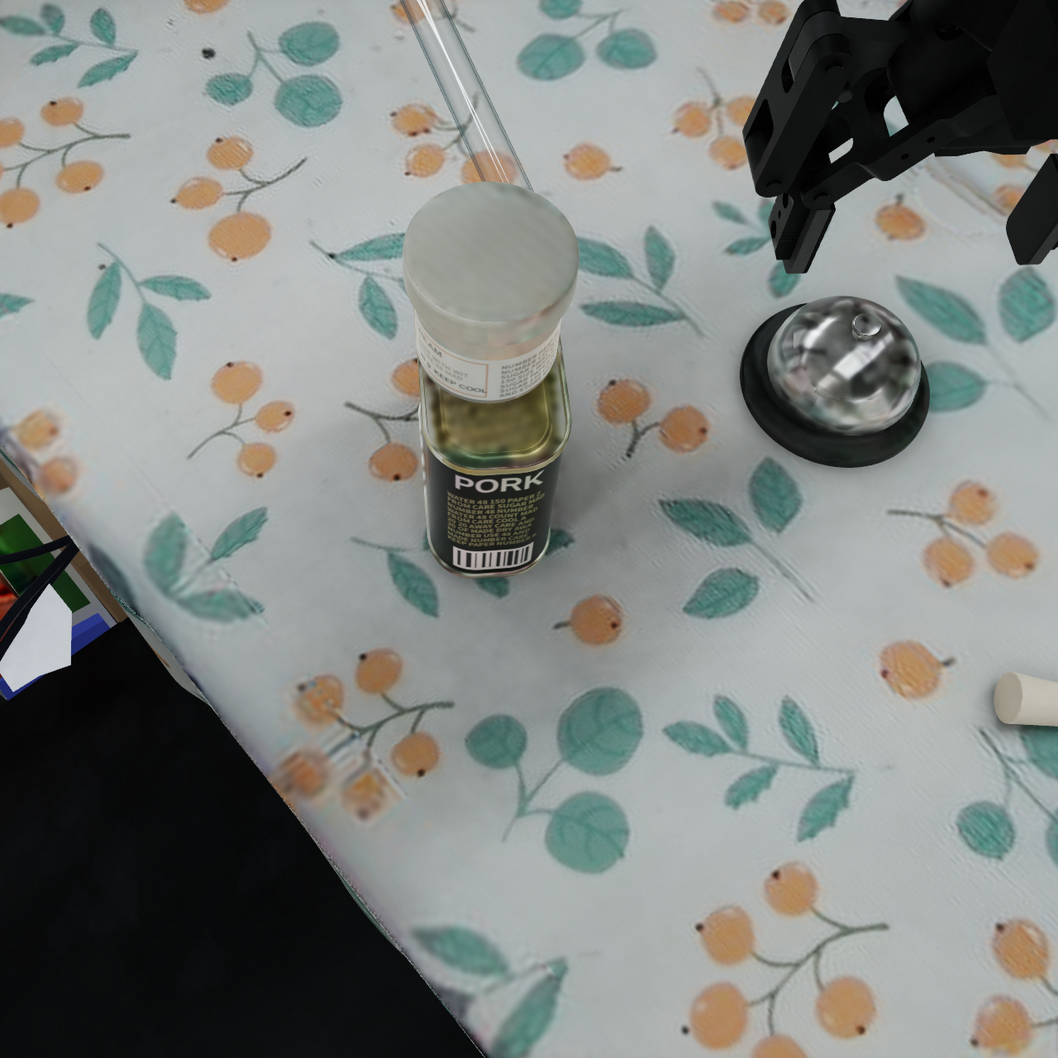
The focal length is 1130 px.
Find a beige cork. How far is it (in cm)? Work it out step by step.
Pixel: (1027, 690)
Endpoints: (1025, 724), (1027, 675)
Span in the image = sqrt((1027 - 1025)^2 + (724 - 675)^2) = 49 px
Physical span: about 1.9 cm
Depth = focal length * physical span / span in the image = 1130 * 1.9 / 49 = 43.8 cm
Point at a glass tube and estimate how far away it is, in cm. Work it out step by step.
Pixel: (458, 98)
Endpoints: (447, 105), (484, 87)
Span in the image = sqrt((484 - 447)^2 + (105 - 87)^2) = 41 px
Physical span: about 2.0 cm
Depth = focal length * physical span / span in the image = 1130 * 2.0 / 41 = 55.1 cm
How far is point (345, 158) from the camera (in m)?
0.548
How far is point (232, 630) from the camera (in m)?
0.443
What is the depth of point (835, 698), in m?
0.447
